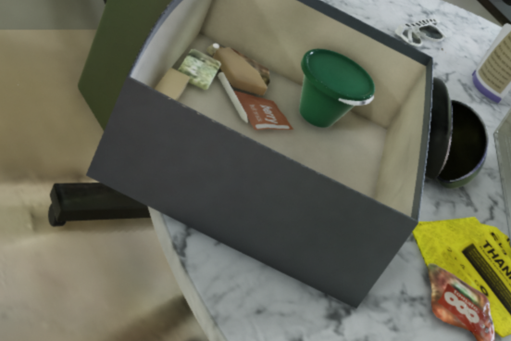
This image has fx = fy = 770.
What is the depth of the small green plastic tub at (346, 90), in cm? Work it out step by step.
Actual size ≈ 8.4 cm
Opposite edges: (301, 87), (374, 90)
Size in the image = √((374 - 301)² + (90 - 87)²) = 73 px
Depth = focal length × actual size / size in the image = 770 × 8.4 / 73 = 88.6 cm
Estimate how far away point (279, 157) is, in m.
0.635
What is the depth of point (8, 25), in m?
1.942
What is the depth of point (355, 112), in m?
0.959
